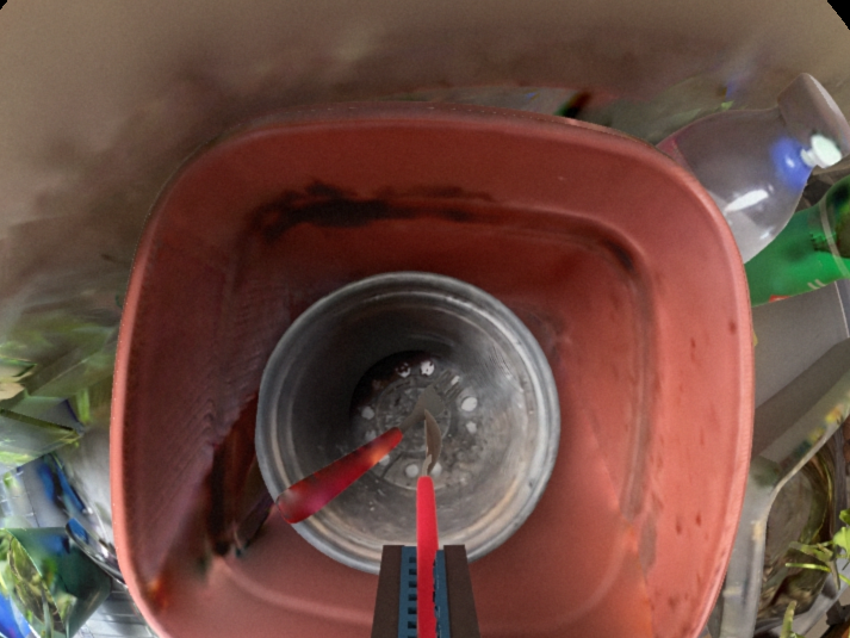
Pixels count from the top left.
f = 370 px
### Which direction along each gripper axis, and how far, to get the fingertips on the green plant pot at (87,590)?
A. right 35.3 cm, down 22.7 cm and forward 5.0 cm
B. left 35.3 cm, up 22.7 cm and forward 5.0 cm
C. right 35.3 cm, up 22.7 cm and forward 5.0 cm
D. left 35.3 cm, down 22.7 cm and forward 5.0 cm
D

